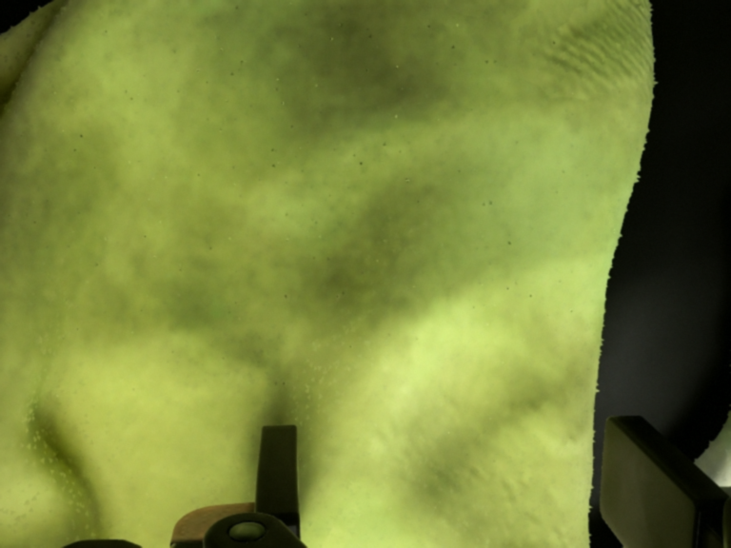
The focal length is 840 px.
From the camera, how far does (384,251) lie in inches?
6.40

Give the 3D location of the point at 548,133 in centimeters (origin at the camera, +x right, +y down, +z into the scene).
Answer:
(3.4, -2.6, 15.4)

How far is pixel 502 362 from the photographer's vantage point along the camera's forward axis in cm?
17.6

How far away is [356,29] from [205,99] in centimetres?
3.2

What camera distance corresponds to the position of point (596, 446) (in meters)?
0.206

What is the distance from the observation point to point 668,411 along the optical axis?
0.675 ft

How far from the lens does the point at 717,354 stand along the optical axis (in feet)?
0.670

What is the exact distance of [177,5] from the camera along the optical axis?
0.150 m

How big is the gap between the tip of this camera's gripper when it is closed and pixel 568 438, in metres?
0.031

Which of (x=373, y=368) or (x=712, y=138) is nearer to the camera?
(x=373, y=368)

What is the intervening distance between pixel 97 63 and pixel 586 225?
0.097 meters

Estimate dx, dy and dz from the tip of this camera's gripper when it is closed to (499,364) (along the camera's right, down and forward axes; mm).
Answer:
(11, -17, 6)

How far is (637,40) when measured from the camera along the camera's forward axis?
0.160m

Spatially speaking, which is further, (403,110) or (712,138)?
(712,138)

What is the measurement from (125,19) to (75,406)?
0.255 feet

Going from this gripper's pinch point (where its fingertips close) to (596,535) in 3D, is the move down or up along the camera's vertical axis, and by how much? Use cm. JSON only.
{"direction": "down", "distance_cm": 2.9}

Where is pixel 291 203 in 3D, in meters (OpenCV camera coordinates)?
(-0.014, -0.014, 0.164)

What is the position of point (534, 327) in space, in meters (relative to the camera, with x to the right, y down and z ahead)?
(0.035, 0.011, 0.176)

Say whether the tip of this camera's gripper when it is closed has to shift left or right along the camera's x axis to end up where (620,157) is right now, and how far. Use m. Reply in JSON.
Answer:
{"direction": "right", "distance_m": 0.032}

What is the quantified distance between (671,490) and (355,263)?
2.75 inches

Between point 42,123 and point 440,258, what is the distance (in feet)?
0.250

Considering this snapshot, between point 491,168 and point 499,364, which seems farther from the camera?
point 499,364

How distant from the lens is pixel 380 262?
0.534 feet

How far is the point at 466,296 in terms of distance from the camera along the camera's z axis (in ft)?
0.548

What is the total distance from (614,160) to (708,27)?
0.051 m
